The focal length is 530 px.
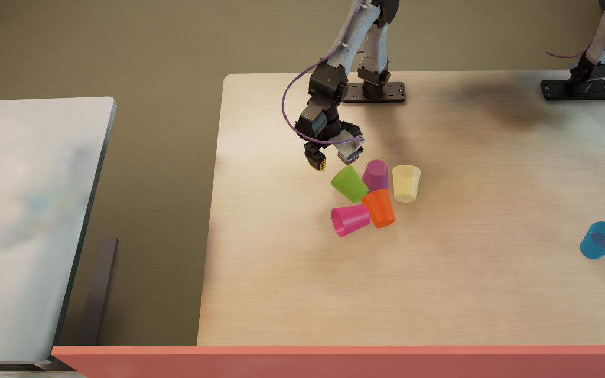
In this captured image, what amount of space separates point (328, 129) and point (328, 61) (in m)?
0.174

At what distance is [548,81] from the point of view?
1652mm

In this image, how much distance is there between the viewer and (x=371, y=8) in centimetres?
122.1

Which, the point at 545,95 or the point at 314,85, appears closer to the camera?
the point at 314,85

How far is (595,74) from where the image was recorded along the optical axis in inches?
59.54

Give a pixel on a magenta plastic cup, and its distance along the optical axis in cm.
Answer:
(349, 218), 136.7 cm

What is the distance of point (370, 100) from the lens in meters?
1.632

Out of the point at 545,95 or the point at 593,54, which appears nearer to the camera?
the point at 593,54

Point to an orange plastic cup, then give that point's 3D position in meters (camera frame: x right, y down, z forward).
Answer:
(383, 211), at (0.209, 0.059, 1.384)

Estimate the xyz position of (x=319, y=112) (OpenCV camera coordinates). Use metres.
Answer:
(0.039, -0.176, 1.231)

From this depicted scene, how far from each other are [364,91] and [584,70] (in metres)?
0.622

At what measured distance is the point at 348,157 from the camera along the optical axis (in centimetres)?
130.4

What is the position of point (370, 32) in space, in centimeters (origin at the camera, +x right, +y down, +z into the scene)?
(17.3, -40.1, 136.8)

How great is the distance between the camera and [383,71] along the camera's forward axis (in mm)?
1524

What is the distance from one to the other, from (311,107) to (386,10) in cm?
28.6

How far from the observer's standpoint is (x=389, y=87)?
165.4 cm

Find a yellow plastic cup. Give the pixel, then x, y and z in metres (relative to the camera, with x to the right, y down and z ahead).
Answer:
(402, 173), at (0.268, -0.040, 1.434)

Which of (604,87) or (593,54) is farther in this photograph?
(604,87)

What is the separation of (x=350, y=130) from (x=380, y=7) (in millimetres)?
302

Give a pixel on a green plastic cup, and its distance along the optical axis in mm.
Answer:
(348,186), 1428 mm

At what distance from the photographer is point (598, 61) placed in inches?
58.35
